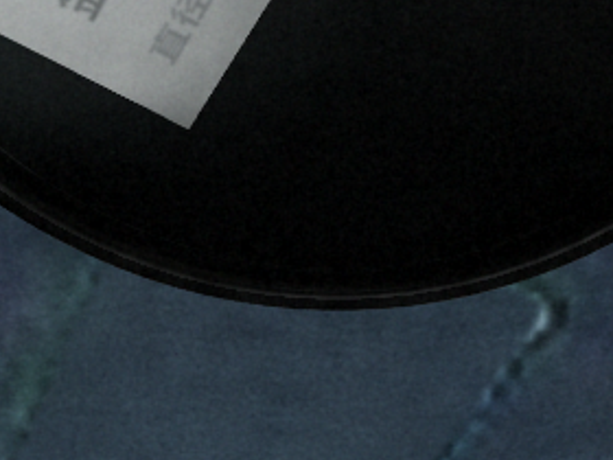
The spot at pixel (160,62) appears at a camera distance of 80mm.
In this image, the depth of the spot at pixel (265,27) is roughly 78mm.
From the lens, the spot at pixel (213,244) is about 90mm away.
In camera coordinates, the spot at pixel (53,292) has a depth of 213mm.
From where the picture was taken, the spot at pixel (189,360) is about 220mm away.
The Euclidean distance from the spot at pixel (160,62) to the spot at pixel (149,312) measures 139mm.
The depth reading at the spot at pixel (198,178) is 86mm.
